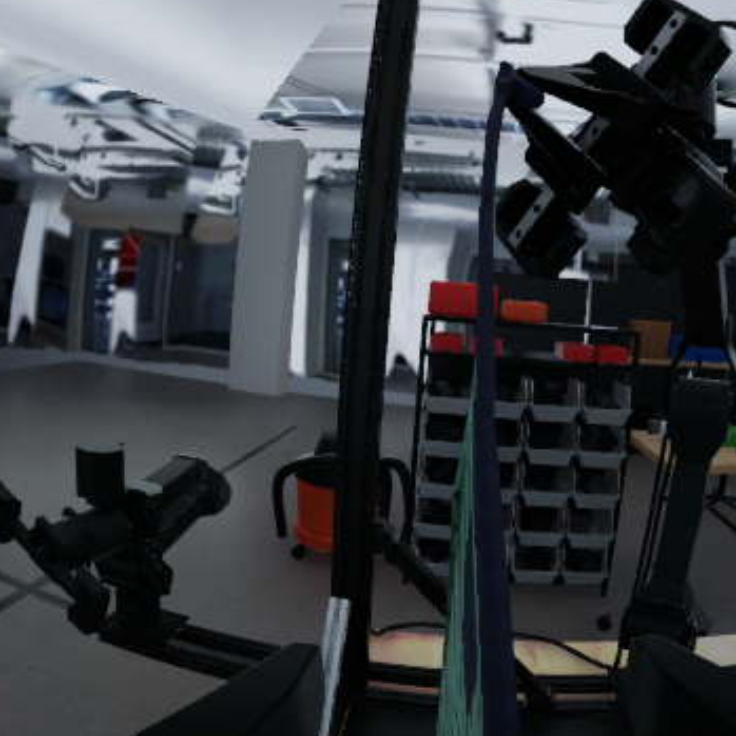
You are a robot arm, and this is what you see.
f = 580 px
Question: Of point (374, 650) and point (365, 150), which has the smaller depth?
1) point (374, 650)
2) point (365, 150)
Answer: 2

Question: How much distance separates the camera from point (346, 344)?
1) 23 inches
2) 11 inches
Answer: 1

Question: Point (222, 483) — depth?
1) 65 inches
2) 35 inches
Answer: 2

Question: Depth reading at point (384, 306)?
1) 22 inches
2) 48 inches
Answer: 1

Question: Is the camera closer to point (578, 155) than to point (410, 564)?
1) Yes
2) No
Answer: 1

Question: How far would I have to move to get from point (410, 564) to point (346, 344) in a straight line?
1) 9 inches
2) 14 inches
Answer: 1

